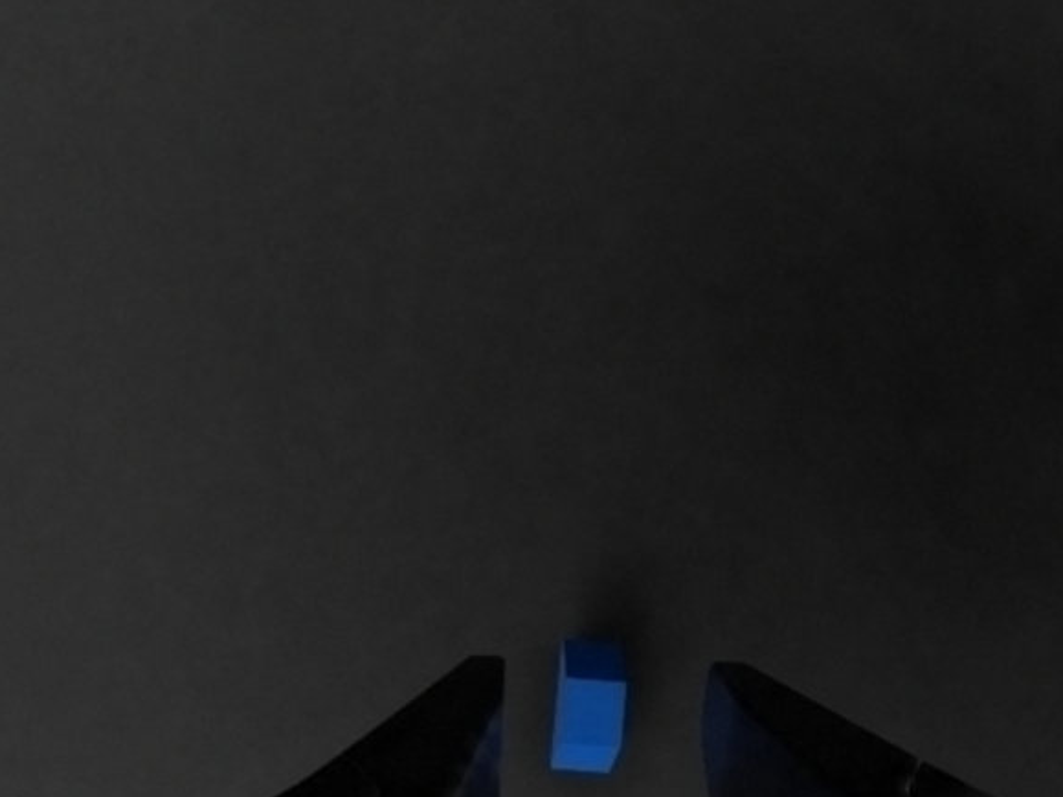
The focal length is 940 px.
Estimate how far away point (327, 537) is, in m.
0.164
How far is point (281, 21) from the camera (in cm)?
18.9
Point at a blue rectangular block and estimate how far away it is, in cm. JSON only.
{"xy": [584, 704], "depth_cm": 13.3}
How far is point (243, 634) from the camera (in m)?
0.161
